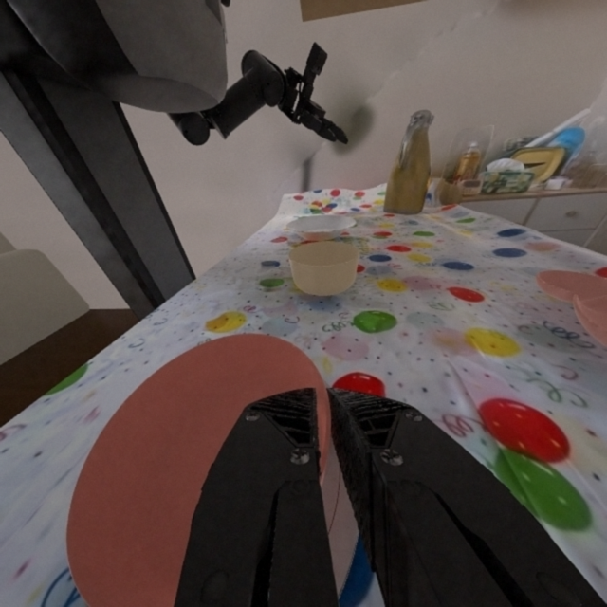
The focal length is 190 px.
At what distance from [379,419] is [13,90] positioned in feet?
1.81

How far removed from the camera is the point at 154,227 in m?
0.43

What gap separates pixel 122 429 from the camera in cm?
9.7

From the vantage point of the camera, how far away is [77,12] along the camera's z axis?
6.92 inches

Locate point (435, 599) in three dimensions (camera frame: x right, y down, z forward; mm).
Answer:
(16, 35, 22)

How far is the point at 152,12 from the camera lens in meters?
0.19

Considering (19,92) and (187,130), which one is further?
(187,130)

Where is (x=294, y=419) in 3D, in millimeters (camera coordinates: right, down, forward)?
(-3, 38, 63)

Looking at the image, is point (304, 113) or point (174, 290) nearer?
point (174, 290)

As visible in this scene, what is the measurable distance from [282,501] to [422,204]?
0.85 meters

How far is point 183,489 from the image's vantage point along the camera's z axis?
0.11m

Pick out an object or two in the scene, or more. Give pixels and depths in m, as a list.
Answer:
- cream bowl [330, 277]: 0.262 m
- gold bottle-shaped container [417, 171]: 0.609 m

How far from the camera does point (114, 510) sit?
82 mm

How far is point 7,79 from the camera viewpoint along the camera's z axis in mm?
247

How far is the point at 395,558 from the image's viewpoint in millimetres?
35

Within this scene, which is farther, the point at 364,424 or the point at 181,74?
the point at 181,74

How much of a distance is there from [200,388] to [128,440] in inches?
1.80

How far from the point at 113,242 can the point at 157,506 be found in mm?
451
